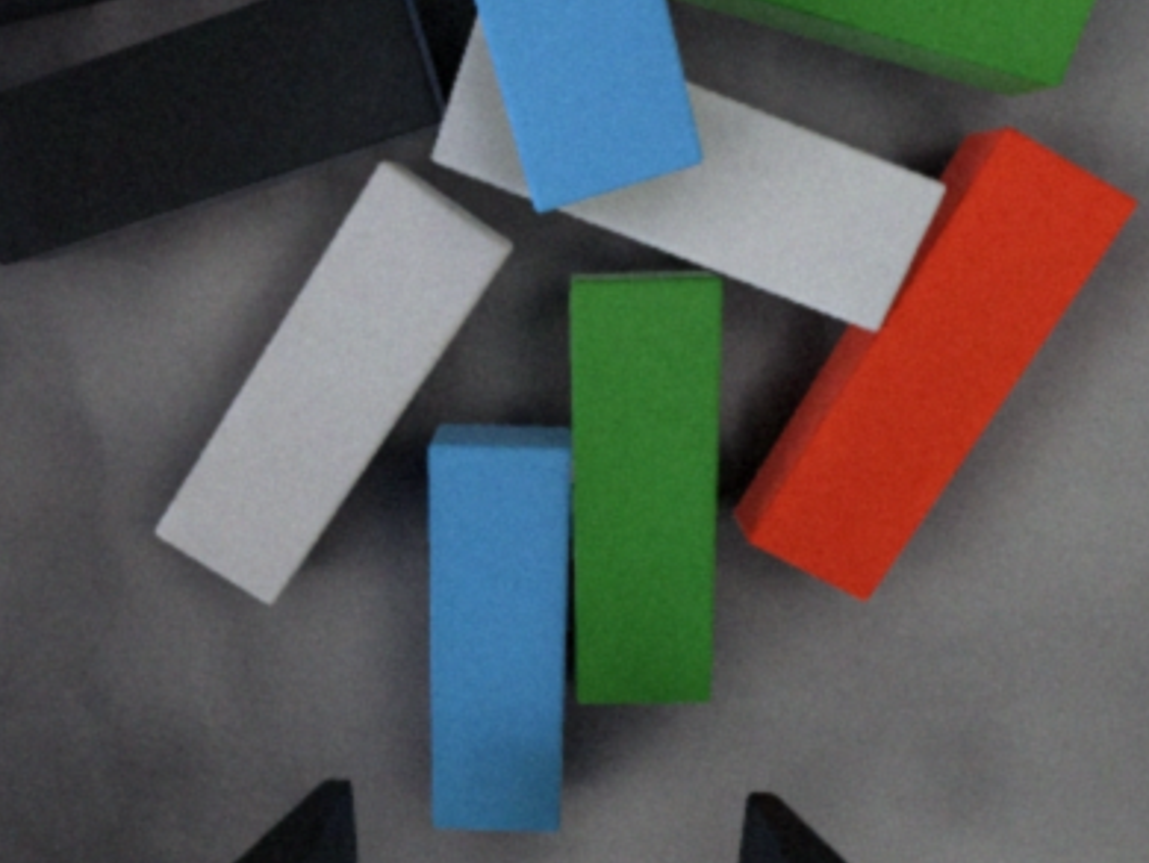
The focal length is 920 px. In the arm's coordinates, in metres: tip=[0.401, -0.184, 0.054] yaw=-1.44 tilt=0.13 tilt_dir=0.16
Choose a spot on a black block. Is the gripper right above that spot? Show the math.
Black block: at (69, 172)
Spot straight below the gripper: (548, 773)
Error right in the picture ≈ -0.052 m
Error up in the picture ≈ 0.071 m
Picture right, in the arm's axes = (cos(yaw), sin(yaw)) = (cos(-1.44), sin(-1.44)) = (0.130, -0.991)
Picture up, in the arm's axes = (-sin(yaw), cos(yaw)) = (0.991, 0.130)
Move = error right * picture right + error up * picture up = -0.052 * (0.130, -0.991) + 0.071 * (0.991, 0.130) = (0.064, 0.061) m
New position = tip + move = (0.401, -0.184) + (0.064, 0.061) = (0.465, -0.123) m
Distance to move = sqrt(0.064^2 + 0.061^2) = 0.088 m
Lined up (within 0.02 m)? 0.088 >= 0.02, so no
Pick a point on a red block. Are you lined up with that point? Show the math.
Red block: at (953, 351)
Spot straight below the gripper: (548, 773)
Error right in the picture ≈ 0.042 m
Error up in the picture ≈ 0.054 m
Picture right, in the arm's axes = (cos(yaw), sin(yaw)) = (cos(-1.44), sin(-1.44)) = (0.130, -0.991)
Picture up, in the arm's axes = (-sin(yaw), cos(yaw)) = (0.991, 0.130)
Move = error right * picture right + error up * picture up = 0.042 * (0.130, -0.991) + 0.054 * (0.991, 0.130) = (0.059, -0.035) m
New position = tip + move = (0.401, -0.184) + (0.059, -0.035) = (0.460, -0.219) m
Distance to move = sqrt(0.059^2 + (-0.035)^2) = 0.069 m
Lined up (within 0.02 m)? 0.069 >= 0.02, so no
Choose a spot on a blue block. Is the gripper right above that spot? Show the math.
Blue block: at (508, 490)
Spot straight below the gripper: (548, 773)
Error right in the picture ≈ -0.005 m
Error up in the picture ≈ 0.037 m
Picture right, in the arm's axes = (cos(yaw), sin(yaw)) = (cos(-1.44), sin(-1.44)) = (0.130, -0.991)
Picture up, in the arm's axes = (-sin(yaw), cos(yaw)) = (0.991, 0.130)
Move = error right * picture right + error up * picture up = -0.005 * (0.130, -0.991) + 0.037 * (0.991, 0.130) = (0.036, 0.010) m
New position = tip + move = (0.401, -0.184) + (0.036, 0.010) = (0.437, -0.174) m
Distance to move = sqrt(0.036^2 + 0.010^2) = 0.037 m
Lined up (within 0.02 m)? 0.037 >= 0.02, so no
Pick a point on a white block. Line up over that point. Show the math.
White block: at (337, 337)
Spot straight below the gripper: (548, 773)
Error right in the picture ≈ -0.024 m
Error up in the picture ≈ 0.055 m
Picture right, in the arm's axes = (cos(yaw), sin(yaw)) = (cos(-1.44), sin(-1.44)) = (0.130, -0.991)
Picture up, in the arm's axes = (-sin(yaw), cos(yaw)) = (0.991, 0.130)
Move = error right * picture right + error up * picture up = -0.024 * (0.130, -0.991) + 0.055 * (0.991, 0.130) = (0.051, 0.031) m
New position = tip + move = (0.401, -0.184) + (0.051, 0.031) = (0.452, -0.153) m
Distance to move = sqrt(0.051^2 + 0.031^2) = 0.060 m
Lined up before moving (within 0.02 m)? 0.060 >= 0.02, so no
